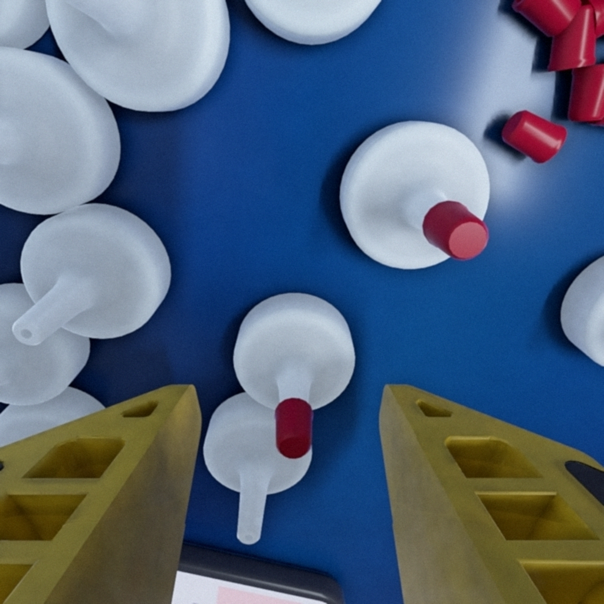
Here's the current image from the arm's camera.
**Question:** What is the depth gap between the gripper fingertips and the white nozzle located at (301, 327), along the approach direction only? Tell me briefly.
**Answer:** 1.7 centimeters in the pointing direction.

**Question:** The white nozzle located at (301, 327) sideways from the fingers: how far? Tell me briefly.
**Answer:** Best guess: 0.3 centimeters right.

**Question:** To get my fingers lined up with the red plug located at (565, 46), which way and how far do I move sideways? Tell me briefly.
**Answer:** Just about 5.6 centimeters right.

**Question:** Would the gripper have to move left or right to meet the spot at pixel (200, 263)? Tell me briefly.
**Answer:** My answer: left.

